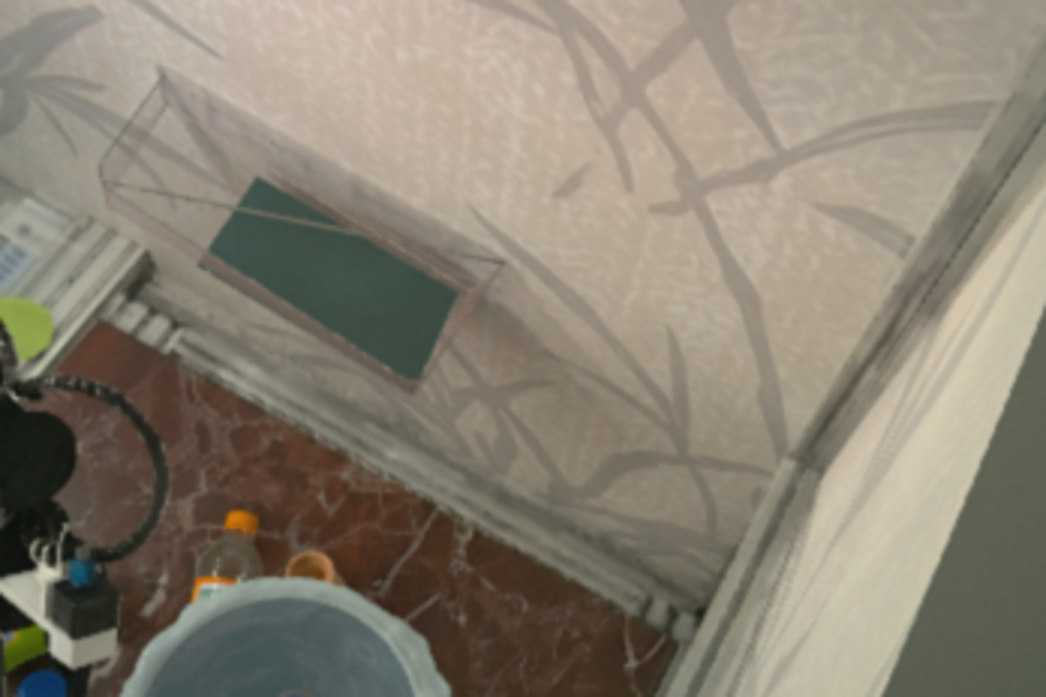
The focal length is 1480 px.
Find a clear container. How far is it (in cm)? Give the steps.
Pixel: (193, 184)
Edges: (129, 123), (457, 330)
Size in pixels = sqrt((457 - 129)^2 + (330 - 123)^2) = 388 px
Actual size: about 34.3 cm
Distance from the camera = focal length * actual size / size in pixels = 1480 * 34.3 / 388 = 130.8 cm
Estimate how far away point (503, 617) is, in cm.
145.9
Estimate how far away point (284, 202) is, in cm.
129.5
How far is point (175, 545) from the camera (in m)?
1.463
